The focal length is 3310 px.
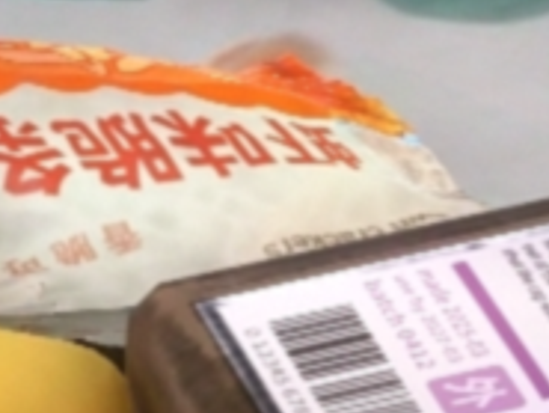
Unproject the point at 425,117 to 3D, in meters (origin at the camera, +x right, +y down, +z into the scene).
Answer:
(0.024, -0.014, 0.523)

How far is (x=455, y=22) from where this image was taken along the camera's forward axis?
55.1 cm

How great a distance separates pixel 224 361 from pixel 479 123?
0.448 ft

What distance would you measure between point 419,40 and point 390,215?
0.320ft

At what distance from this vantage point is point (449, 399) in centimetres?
38.3

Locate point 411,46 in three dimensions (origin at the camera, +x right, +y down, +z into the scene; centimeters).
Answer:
(2.2, -2.6, 54.4)

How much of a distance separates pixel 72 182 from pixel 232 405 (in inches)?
2.64

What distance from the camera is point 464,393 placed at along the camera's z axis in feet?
1.260

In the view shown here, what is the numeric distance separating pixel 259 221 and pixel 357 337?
5.4 centimetres

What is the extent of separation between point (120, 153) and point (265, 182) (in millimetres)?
20

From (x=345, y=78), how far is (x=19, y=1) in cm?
6.3

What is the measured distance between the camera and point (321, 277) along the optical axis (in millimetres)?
408

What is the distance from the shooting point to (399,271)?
0.408 m

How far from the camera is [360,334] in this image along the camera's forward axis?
396 mm

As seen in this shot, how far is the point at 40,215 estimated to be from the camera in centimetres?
43.7

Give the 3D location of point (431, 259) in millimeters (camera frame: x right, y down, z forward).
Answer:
(20, 7, 410)

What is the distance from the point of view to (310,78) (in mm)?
520

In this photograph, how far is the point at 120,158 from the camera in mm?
449
